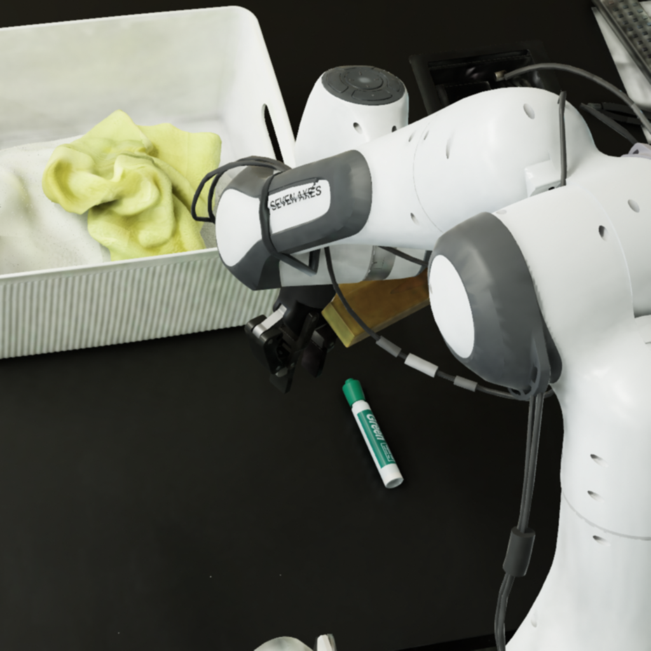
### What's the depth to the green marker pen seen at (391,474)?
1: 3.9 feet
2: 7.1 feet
2: 7.1 feet

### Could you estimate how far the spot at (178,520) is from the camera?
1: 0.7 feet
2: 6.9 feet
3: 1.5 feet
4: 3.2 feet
2: 6.9 feet

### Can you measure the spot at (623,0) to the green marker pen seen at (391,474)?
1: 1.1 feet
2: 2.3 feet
2: 2.3 feet

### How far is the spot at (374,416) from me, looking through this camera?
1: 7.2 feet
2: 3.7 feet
1: 7.2 feet

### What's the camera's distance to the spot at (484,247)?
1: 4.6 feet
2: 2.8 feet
1: 4.6 feet

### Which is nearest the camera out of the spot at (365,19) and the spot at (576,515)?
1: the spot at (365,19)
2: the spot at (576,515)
2: the spot at (576,515)

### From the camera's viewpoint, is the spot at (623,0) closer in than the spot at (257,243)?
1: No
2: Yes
1: No

